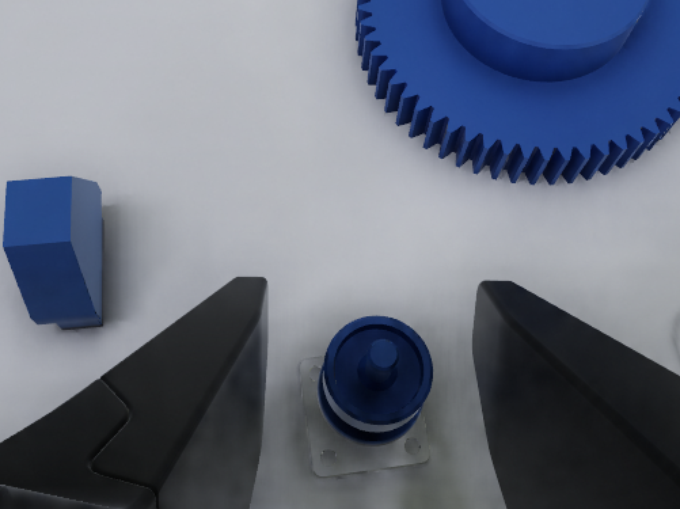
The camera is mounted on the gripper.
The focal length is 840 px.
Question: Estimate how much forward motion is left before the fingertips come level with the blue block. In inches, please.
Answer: Counting only the direction the gripper points, the blue block is ahead of the jaw tips by 0.3 in.

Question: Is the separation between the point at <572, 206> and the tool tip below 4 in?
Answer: yep

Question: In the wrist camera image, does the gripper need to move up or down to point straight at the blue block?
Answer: Seen from the hand camera, aiming at the blue block calls for a shift up.

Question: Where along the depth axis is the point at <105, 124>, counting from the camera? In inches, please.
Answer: The distance from the camera to the point at <105, 124> is 5.8 in.

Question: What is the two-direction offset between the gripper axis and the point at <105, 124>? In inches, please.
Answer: Aligning the claw with the point at <105, 124> in the gripper's frame takes 1.7 in to the left and 0.5 in up.

